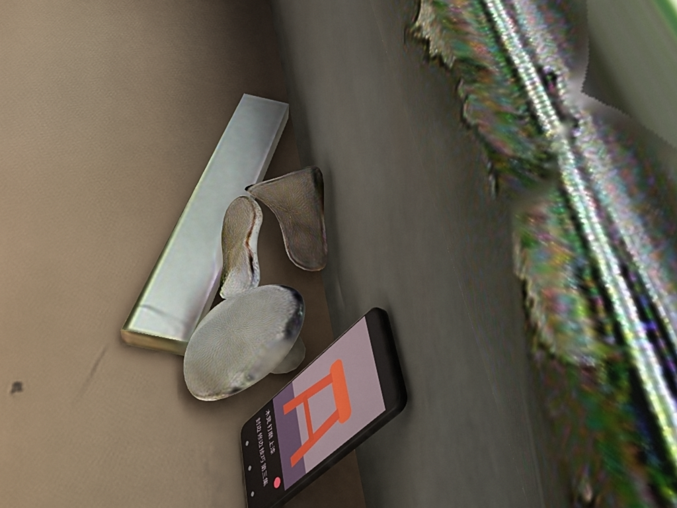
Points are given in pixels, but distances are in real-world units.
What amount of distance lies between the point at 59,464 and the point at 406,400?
25.4 cm

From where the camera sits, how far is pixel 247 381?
64.9 cm

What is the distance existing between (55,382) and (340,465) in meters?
0.213

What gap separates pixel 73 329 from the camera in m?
0.713

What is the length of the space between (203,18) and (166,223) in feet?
0.972

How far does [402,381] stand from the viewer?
545 millimetres

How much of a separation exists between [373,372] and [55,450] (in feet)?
0.782

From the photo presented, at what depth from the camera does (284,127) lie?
2.912 feet

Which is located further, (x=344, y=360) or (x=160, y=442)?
(x=160, y=442)

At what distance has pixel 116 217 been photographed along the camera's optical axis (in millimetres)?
793

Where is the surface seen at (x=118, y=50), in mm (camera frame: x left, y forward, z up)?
(219, 943, 202)

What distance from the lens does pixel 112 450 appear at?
649 millimetres

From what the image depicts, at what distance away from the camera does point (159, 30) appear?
0.971 meters

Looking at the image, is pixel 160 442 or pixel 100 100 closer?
pixel 160 442

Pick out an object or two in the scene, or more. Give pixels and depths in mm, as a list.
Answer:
- black phone [363,399]: 560 mm

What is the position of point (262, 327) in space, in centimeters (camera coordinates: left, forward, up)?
(5.3, 65.5, -5.0)

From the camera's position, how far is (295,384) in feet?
2.040
